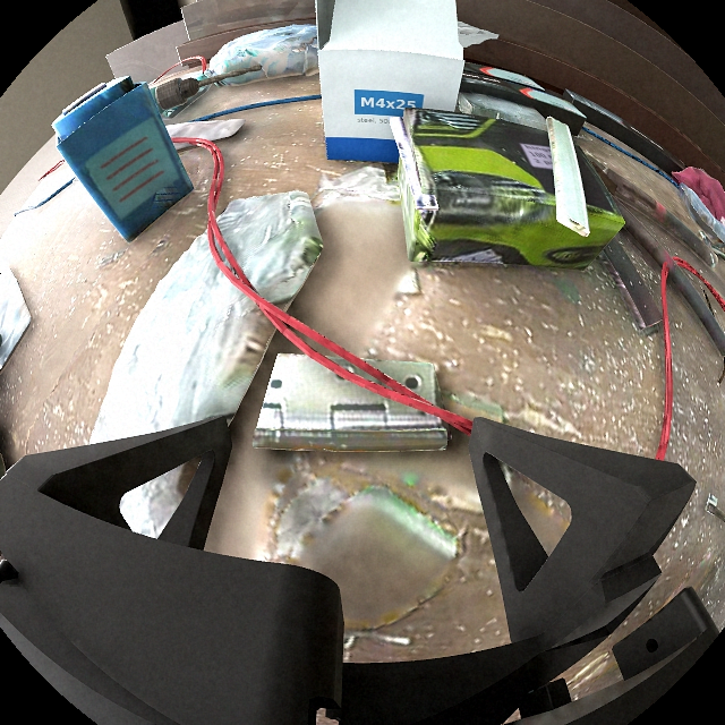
Query: farther from camera: the pale strip located at (572, 201) than the blue box located at (139, 165)?
Result: No
Query: distance camera the red cord located at (241, 284)
Result: About 11.8 cm
Query: Depth reading at pixel (145, 281)?
Result: About 14.8 cm
Query: Pixel (43, 394): more than 5.2 cm from the lens or not?
Result: Yes
Query: what depth is pixel (96, 337) at
Result: About 13.6 cm
Query: How far is pixel (365, 117) from me, looking through this camera?
Result: About 14.8 cm
Query: Camera distance of pixel (591, 352)?
Result: About 13.3 cm
Query: Give the 3D distance separating the blue box located at (139, 165) and the pale strip located at (572, 201).
Result: About 23.7 cm
